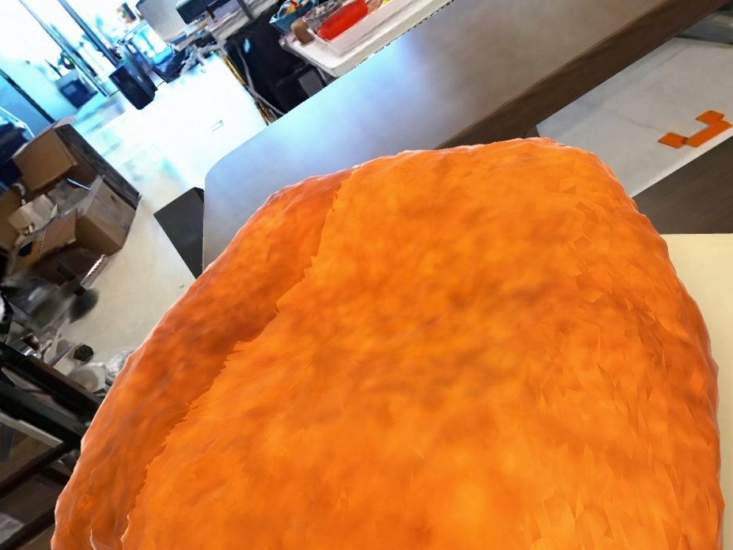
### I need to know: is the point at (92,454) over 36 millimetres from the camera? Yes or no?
yes

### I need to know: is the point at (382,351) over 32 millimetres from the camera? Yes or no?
yes

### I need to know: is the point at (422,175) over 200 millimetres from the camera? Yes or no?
no

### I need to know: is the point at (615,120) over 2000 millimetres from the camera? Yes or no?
no

